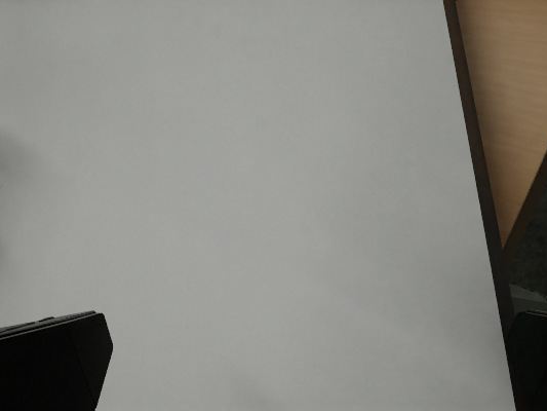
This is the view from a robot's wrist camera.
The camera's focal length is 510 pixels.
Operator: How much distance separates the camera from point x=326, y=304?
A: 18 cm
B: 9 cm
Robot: A: 18 cm
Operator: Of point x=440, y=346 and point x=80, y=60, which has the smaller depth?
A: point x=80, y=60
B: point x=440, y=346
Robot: B: point x=440, y=346
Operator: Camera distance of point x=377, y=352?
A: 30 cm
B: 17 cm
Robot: B: 17 cm
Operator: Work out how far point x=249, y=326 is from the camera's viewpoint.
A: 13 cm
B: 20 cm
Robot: B: 20 cm
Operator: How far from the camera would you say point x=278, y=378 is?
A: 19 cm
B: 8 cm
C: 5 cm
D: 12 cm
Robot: A: 19 cm
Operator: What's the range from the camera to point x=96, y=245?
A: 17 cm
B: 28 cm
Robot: B: 28 cm
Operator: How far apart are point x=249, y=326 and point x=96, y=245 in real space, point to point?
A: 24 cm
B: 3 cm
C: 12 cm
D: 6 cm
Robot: C: 12 cm
